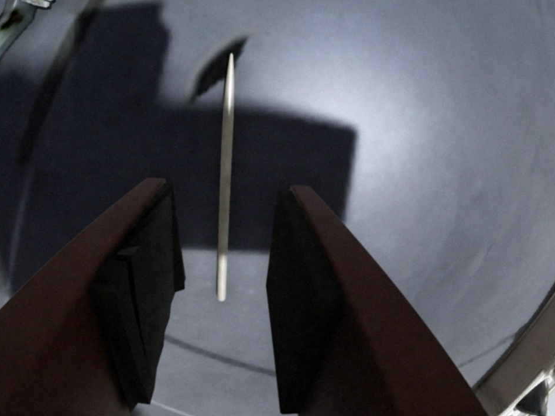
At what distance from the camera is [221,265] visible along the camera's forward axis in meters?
0.093

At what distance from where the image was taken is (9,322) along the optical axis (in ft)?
0.053

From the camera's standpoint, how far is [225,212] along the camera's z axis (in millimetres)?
87

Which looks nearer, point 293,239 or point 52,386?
point 52,386

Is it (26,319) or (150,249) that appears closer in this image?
(26,319)

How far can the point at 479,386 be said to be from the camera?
166mm

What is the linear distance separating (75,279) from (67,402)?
1.3cm

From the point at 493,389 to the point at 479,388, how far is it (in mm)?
15

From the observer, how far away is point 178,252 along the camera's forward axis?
0.061 metres

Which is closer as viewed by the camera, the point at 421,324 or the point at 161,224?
the point at 421,324

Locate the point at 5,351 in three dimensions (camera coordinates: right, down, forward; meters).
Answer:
(-0.021, 0.011, 0.013)

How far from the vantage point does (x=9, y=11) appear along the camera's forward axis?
1.76 inches

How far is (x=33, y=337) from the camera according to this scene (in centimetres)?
1.6

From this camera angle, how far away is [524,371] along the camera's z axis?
0.442ft

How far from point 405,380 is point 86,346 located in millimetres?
30

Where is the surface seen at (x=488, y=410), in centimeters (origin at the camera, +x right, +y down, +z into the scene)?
(17.4, 15.3, 14.6)

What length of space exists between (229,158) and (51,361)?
0.070m
